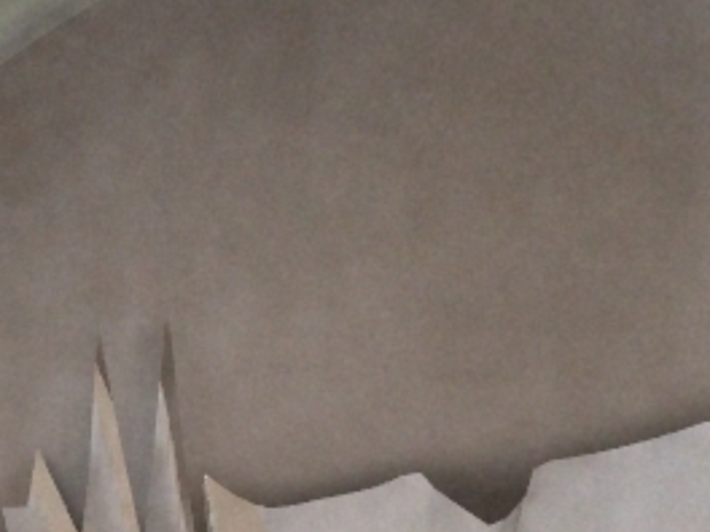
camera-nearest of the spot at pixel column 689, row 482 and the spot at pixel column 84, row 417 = The spot at pixel column 84, row 417.
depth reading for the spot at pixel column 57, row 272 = 135mm.
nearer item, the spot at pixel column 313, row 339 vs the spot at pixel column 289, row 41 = The spot at pixel column 289, row 41.
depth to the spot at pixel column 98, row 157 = 127mm.
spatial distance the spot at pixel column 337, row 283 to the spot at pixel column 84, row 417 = 26mm.
